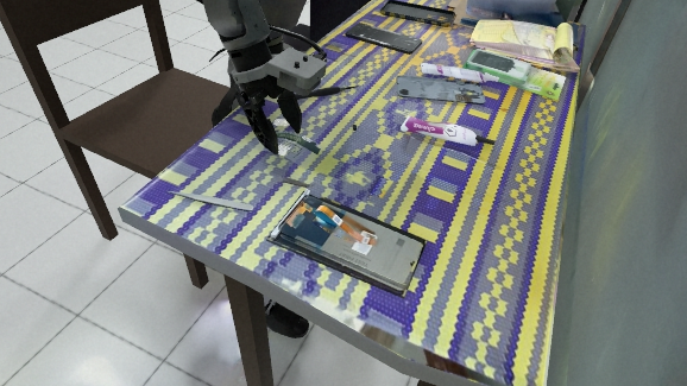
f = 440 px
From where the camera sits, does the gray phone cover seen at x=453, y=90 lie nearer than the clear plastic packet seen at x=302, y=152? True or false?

false

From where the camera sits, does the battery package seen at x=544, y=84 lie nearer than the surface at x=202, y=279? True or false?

true

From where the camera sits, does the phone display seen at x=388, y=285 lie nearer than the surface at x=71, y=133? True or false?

true

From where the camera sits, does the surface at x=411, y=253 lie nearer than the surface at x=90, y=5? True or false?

true

